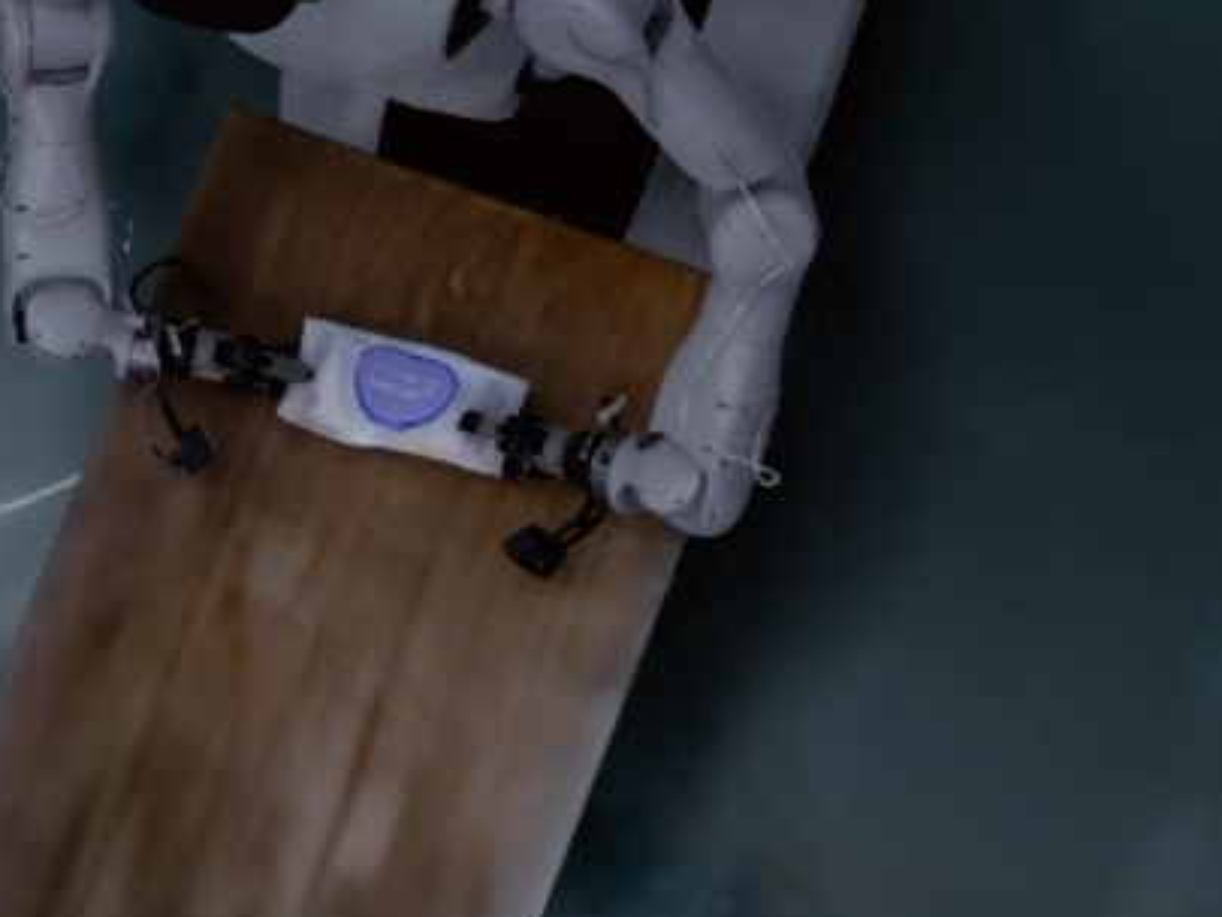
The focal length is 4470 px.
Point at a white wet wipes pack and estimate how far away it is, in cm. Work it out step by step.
Pixel: (357, 378)
Opposite edges: (390, 448), (416, 344)
Apparent size = √((416 − 390)² + (448 − 344)²) = 107 px
Real size ≈ 10.7 cm
Depth = focal length × real size / apparent size = 4470 × 10.7 / 107 = 447.0 cm
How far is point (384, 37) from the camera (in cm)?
393.2
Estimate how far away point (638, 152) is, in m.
5.072
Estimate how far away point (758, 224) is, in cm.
405.3
